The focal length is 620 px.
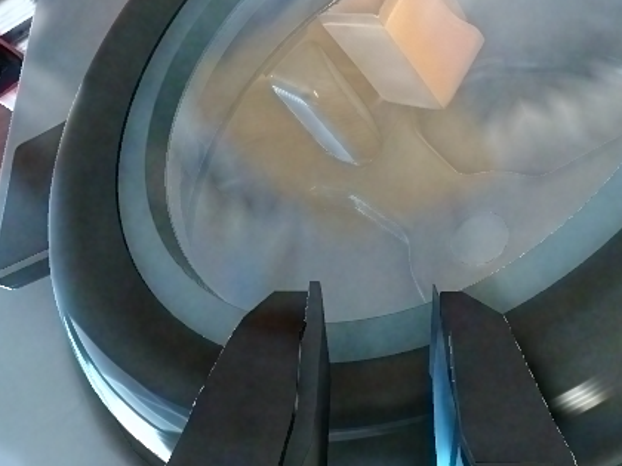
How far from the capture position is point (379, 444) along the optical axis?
0.118 metres

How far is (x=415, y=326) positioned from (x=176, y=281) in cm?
7.6

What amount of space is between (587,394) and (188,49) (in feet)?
0.618

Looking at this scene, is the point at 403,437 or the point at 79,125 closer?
the point at 403,437

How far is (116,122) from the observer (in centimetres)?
22.5

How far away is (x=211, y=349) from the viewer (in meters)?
0.158

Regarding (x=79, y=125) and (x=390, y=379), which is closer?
(x=390, y=379)

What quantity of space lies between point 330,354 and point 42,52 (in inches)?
10.49

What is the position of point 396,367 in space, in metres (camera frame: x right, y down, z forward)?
(0.018, 0.029, 0.128)

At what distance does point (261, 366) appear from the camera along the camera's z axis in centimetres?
9.5

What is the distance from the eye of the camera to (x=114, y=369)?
164 millimetres

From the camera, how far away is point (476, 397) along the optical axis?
8.7cm

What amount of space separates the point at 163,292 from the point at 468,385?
11.2 cm

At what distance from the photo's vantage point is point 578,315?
10.9 cm

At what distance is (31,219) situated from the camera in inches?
8.57

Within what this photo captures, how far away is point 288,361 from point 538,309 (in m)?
0.053

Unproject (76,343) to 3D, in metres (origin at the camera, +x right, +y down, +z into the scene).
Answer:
(-0.064, 0.031, 0.179)

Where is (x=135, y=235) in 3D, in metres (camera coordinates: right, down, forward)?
(-0.053, 0.001, 0.197)

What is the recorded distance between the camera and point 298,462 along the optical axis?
84 millimetres

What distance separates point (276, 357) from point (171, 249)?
0.102 metres
